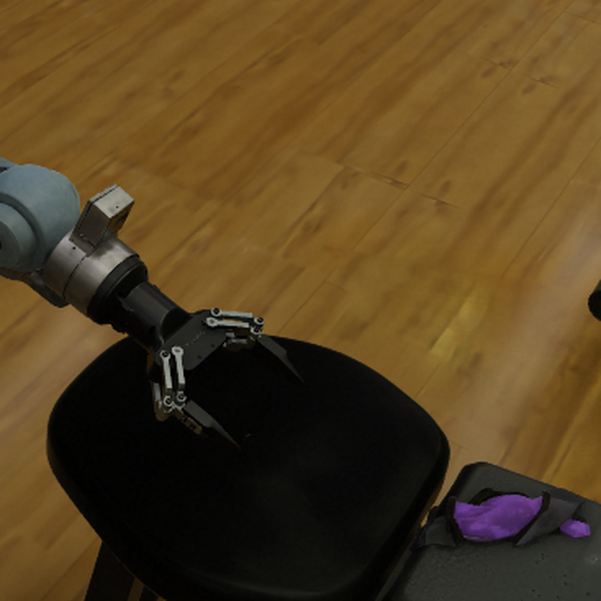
<question>Identify whichever of point 397,403 and point 248,564 lies farther from the camera. Use a full sentence.</question>
<answer>Comparing point 248,564 and point 397,403, the more distant object is point 397,403.</answer>
<question>Between point 305,366 and point 423,583, which is nearer the lens? Use a full sentence.</question>
<answer>Out of point 423,583 and point 305,366, closest to the camera is point 423,583.</answer>
<question>From this vantage point, how far off is point 523,505? I need it in m. A rough figure will do. Use a full sentence.</question>
<answer>In this image, the depth of point 523,505 is roughly 1.4 m.</answer>
<question>Where along the depth axis is point 38,253, counting from the camera? I need it in m. A rough figure will do. Use a full sentence.</question>
<answer>By my estimate, point 38,253 is 1.3 m from the camera.</answer>
<question>Does the gap between the lens and point 361,600 exceed 1 m? (yes/no)</question>
<answer>yes</answer>
<question>Find the distance between point 523,505 and point 361,600. I need it in m. A rough figure will do. Use a full sentence.</question>
<answer>The real-world distance between point 523,505 and point 361,600 is approximately 0.2 m.</answer>
